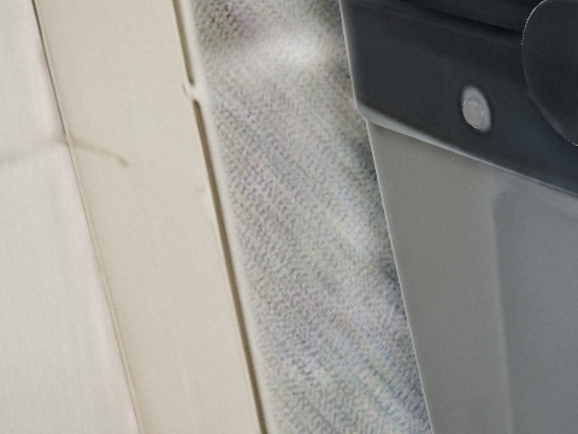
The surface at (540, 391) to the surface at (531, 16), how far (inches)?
around 6.9 inches
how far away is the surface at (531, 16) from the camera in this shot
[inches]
around 22.3 inches
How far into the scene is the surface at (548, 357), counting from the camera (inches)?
around 25.9 inches
